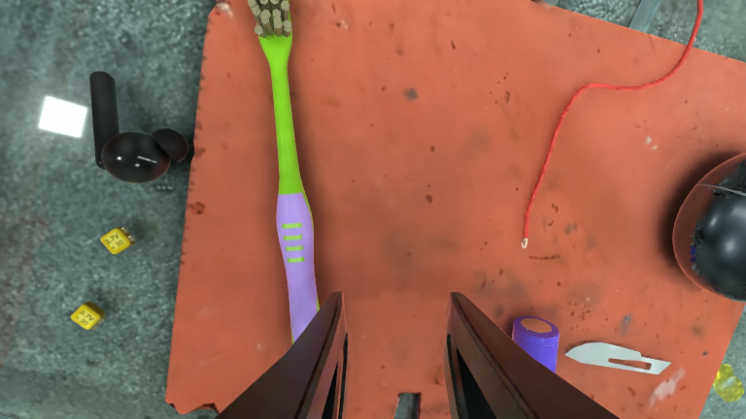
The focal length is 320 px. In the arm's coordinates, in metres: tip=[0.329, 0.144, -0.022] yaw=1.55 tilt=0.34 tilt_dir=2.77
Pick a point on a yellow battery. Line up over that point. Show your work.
Yellow battery: pixel (118, 236)
Where the gripper would land: (378, 267)
Offset right in the image ≈ -0.100 m
Offset up in the image ≈ 0.016 m
Image right, in the arm's axes = (cos(yaw), sin(yaw)) = (cos(1.55), sin(1.55)) = (0.021, 1.000)
Image up, in the arm's axes = (-sin(yaw), cos(yaw)) = (-1.000, 0.021)
Move = offset right × image right + offset up × image up = -0.100 × (0.021, 1.000) + 0.016 × (-1.000, 0.021) = (-0.018, -0.100) m
Goal = tip + move = (0.329, 0.144) + (-0.018, -0.100) = (0.311, 0.044) m
Length of the move = √((-0.018)² + (-0.100)²) = 0.102 m
Already lined up (within 0.02 m)? 0.102 ≥ 0.02, so no
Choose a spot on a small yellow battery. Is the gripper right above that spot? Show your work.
Small yellow battery: pixel (91, 316)
Where the gripper would land: (378, 267)
Offset right in the image ≈ -0.115 m
Offset up in the image ≈ -0.016 m
Image right, in the arm's axes = (cos(yaw), sin(yaw)) = (cos(1.55), sin(1.55)) = (0.021, 1.000)
Image up, in the arm's axes = (-sin(yaw), cos(yaw)) = (-1.000, 0.021)
Move = offset right × image right + offset up × image up = -0.115 × (0.021, 1.000) + (-0.016) × (-1.000, 0.021) = (0.014, -0.115) m
Goal = tip + move = (0.329, 0.144) + (0.014, -0.115) = (0.343, 0.029) m
Length of the move = √(0.014² + (-0.115)²) = 0.116 m
Lined up (within 0.02 m)? 0.116 ≥ 0.02, so no
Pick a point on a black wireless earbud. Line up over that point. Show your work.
Black wireless earbud: pixel (122, 152)
Where the gripper would land: (378, 267)
Offset right in the image ≈ -0.088 m
Offset up in the image ≈ 0.047 m
Image right, in the arm's axes = (cos(yaw), sin(yaw)) = (cos(1.55), sin(1.55)) = (0.021, 1.000)
Image up, in the arm's axes = (-sin(yaw), cos(yaw)) = (-1.000, 0.021)
Move = offset right × image right + offset up × image up = -0.088 × (0.021, 1.000) + 0.047 × (-1.000, 0.021) = (-0.049, -0.087) m
Goal = tip + move = (0.329, 0.144) + (-0.049, -0.087) = (0.280, 0.057) m
Length of the move = √((-0.049)² + (-0.087)²) = 0.100 m
Already lined up (within 0.02 m)? 0.100 ≥ 0.02, so no
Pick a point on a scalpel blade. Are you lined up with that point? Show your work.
Scalpel blade: pixel (579, 354)
Where the gripper would land: (378, 267)
Offset right in the image ≈ 0.097 m
Offset up in the image ≈ -0.047 m
Image right, in the arm's axes = (cos(yaw), sin(yaw)) = (cos(1.55), sin(1.55)) = (0.021, 1.000)
Image up, in the arm's axes = (-sin(yaw), cos(yaw)) = (-1.000, 0.021)
Move = offset right × image right + offset up × image up = 0.097 × (0.021, 1.000) + (-0.047) × (-1.000, 0.021) = (0.049, 0.096) m
Goal = tip + move = (0.329, 0.144) + (0.049, 0.096) = (0.378, 0.240) m
Length of the move = √(0.049² + 0.096²) = 0.108 m
Lined up (within 0.02 m)? 0.108 ≥ 0.02, so no
